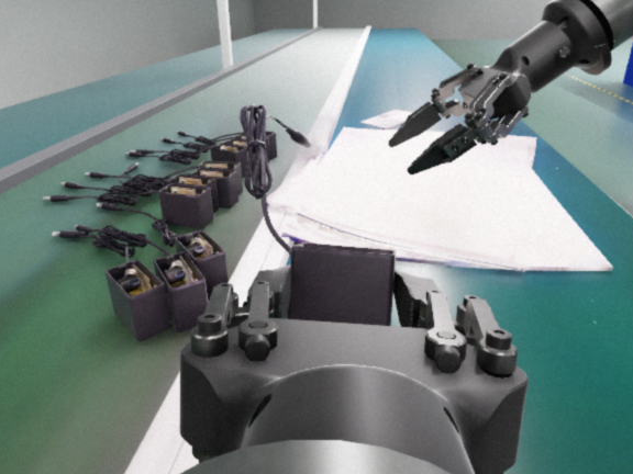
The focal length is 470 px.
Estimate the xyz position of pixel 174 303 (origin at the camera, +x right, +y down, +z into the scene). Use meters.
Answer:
(-0.102, 0.047, 0.337)

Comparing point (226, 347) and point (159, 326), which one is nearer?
point (226, 347)

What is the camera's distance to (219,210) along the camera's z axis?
1.803ft

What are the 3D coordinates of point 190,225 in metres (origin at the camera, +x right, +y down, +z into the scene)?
(-0.136, -0.013, 0.502)

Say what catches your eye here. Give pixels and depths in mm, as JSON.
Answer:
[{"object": "plug housing", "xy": [145, 302], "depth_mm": 331}, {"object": "adapter", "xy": [224, 189], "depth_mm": 537}]

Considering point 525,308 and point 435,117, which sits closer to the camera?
point 525,308

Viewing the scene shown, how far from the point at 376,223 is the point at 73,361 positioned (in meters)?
0.302

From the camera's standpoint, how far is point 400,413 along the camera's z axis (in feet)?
0.280

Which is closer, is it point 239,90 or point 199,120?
point 199,120

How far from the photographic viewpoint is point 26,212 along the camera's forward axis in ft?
1.805

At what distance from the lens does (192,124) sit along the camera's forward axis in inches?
36.20

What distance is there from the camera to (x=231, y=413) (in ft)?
0.370

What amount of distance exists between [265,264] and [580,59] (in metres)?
0.326

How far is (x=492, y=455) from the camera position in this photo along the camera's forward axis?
118 millimetres

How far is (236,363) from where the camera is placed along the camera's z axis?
0.122 metres

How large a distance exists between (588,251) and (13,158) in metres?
0.808

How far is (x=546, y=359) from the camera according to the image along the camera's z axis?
324mm

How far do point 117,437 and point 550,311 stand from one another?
319 millimetres
